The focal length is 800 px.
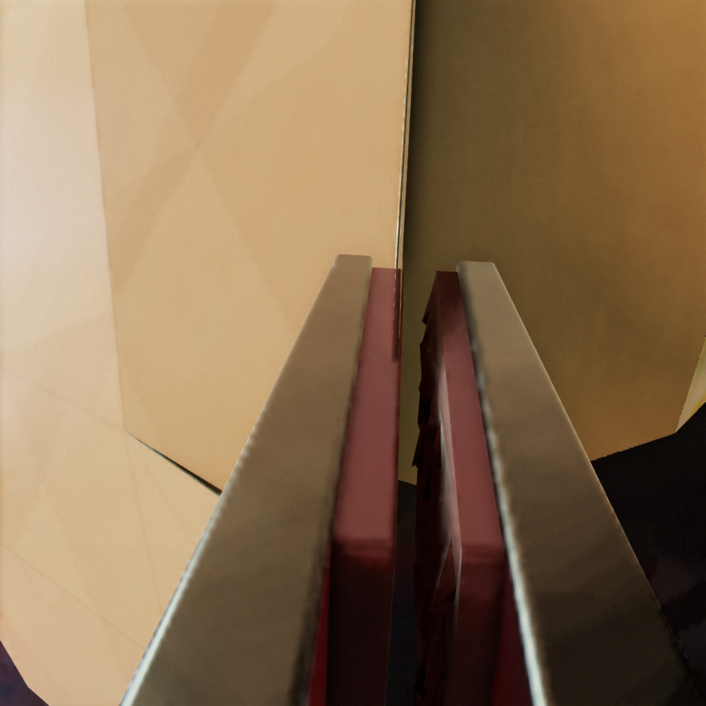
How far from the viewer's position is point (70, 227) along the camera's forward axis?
0.582ft

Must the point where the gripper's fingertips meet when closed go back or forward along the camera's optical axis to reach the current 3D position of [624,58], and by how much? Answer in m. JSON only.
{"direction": "forward", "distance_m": 0.029}

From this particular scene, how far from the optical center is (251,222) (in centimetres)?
14.5

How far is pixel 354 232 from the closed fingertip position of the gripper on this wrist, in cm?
5.8

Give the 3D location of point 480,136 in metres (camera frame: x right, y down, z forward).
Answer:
(0.020, -0.034, 0.124)

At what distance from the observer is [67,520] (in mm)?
222

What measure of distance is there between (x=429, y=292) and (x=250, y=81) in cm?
4.7

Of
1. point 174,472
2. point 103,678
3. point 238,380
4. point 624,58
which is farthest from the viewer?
point 103,678

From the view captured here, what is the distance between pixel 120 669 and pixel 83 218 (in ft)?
0.440

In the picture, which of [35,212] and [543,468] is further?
[35,212]

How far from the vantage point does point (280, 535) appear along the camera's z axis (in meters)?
0.036

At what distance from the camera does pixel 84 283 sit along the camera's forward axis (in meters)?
0.181

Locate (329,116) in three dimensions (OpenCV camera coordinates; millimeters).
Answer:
(-4, -38, 129)

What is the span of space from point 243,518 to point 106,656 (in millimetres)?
223

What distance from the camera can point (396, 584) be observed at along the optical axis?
0.226m

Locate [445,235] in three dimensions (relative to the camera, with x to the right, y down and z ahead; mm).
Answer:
(15, -20, 133)

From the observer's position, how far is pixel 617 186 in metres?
0.114

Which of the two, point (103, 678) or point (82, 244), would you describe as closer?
point (82, 244)

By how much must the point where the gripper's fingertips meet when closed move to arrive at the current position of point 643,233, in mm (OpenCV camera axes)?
(36, -19, 35)

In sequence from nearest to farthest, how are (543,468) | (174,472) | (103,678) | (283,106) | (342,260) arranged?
(543,468) → (342,260) → (283,106) → (174,472) → (103,678)

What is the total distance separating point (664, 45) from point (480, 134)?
2.9cm

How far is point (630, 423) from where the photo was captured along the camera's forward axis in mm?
126

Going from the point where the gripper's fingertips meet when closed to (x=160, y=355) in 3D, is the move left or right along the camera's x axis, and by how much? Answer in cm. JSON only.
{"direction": "left", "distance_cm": 4.7}

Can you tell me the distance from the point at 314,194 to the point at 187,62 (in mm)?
34

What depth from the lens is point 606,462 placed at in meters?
0.174

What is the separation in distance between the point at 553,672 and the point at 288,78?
118 mm

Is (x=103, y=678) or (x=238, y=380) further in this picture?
(x=103, y=678)
